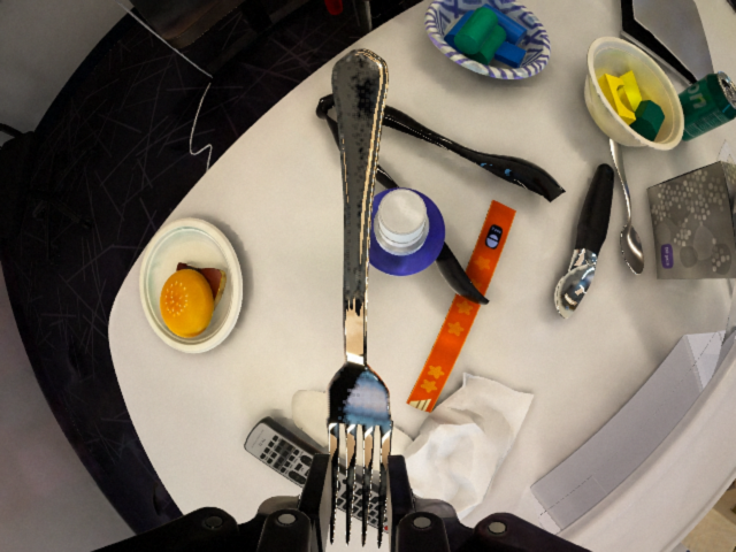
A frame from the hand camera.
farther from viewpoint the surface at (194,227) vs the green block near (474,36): The surface at (194,227)
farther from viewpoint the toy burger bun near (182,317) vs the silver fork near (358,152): The toy burger bun
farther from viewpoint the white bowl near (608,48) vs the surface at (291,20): The surface at (291,20)
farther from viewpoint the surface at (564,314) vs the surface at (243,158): The surface at (243,158)
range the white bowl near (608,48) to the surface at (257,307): 0.519m
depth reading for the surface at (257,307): 0.327m
